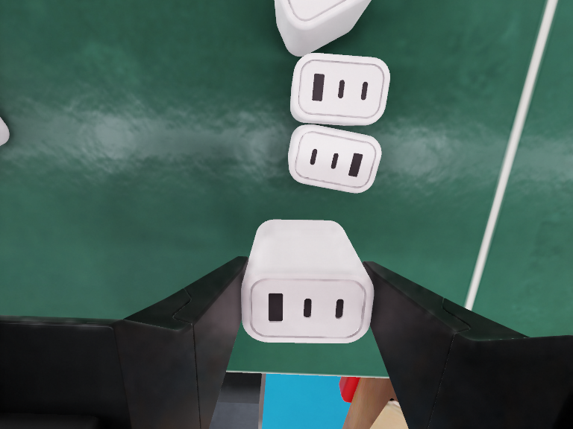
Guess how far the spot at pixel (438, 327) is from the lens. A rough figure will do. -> 0.06 m
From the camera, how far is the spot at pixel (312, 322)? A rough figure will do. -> 0.09 m
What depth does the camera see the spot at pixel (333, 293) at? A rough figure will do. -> 0.09 m
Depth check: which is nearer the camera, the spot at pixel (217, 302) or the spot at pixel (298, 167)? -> The spot at pixel (217, 302)
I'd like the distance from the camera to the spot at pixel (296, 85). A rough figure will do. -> 0.13 m
